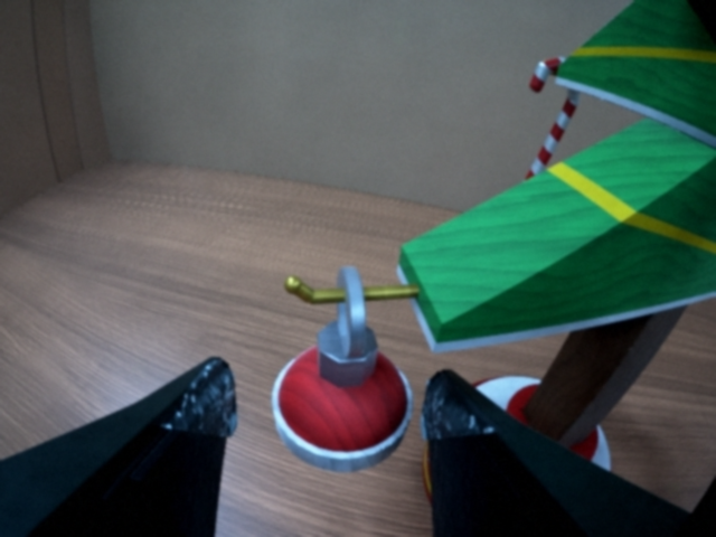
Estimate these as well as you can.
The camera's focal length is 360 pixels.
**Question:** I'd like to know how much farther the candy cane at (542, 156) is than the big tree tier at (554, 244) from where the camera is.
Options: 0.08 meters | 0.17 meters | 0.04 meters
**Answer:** 0.08 meters

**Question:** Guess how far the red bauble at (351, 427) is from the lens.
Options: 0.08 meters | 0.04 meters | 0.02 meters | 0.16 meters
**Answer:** 0.08 meters

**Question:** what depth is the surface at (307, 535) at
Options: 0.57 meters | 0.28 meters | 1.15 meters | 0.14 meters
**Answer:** 0.14 meters

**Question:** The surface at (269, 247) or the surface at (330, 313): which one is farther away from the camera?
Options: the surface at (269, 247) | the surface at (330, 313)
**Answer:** the surface at (269, 247)

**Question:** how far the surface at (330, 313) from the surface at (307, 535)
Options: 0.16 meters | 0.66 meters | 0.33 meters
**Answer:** 0.16 meters

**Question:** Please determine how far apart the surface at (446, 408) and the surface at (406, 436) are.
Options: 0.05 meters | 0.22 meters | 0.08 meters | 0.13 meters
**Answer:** 0.13 meters

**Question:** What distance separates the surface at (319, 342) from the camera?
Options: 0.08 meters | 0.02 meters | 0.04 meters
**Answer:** 0.08 meters

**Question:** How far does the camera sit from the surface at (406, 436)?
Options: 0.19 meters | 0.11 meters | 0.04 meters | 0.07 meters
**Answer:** 0.19 meters

